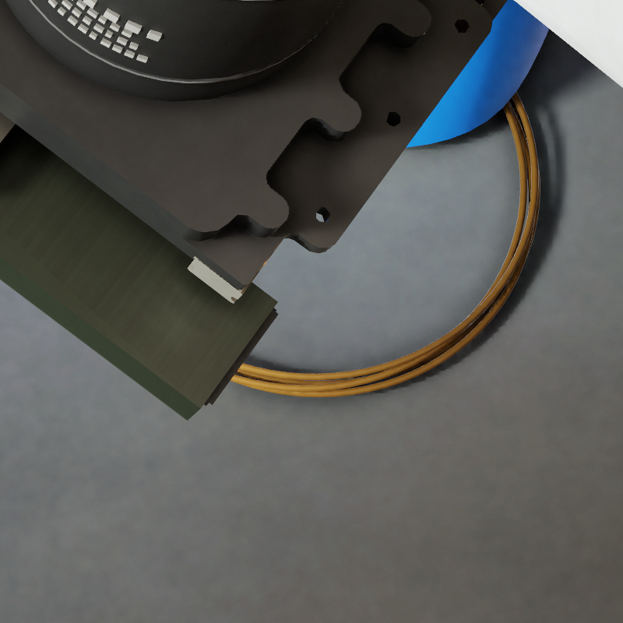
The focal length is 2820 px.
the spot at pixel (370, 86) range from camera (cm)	44.1
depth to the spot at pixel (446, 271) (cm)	74.6
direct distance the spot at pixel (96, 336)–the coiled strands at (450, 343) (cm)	30.2
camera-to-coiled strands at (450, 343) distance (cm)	73.4
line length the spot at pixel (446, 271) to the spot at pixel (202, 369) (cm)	31.0
